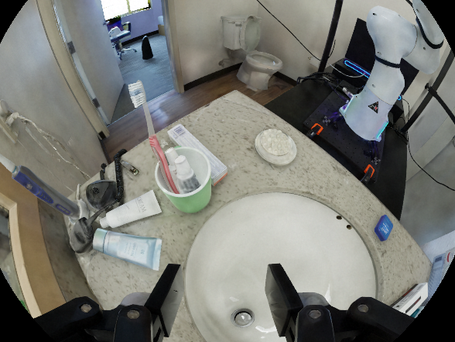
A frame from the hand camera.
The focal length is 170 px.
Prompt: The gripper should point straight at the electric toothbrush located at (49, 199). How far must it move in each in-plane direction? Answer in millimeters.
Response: About 271 millimetres left and 4 millimetres up.

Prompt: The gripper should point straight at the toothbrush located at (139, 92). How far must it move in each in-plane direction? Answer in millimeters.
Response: About 91 millimetres left and 139 millimetres up.

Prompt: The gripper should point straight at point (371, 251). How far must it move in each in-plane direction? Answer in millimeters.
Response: About 309 millimetres right and 127 millimetres down.

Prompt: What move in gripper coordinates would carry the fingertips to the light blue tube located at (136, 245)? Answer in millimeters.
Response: The gripper should go 138 millimetres left, 66 millimetres down and 144 millimetres forward.

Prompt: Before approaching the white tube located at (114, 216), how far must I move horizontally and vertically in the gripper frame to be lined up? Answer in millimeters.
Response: To center the white tube located at (114, 216) on the tool axis, the gripper moves 179 millimetres left and 25 millimetres down.

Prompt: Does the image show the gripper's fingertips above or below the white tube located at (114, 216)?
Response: The gripper's fingertips appear below the white tube located at (114, 216) in the image.

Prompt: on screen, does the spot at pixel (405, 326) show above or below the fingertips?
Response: The spot at pixel (405, 326) appears below the fingertips in the shot.

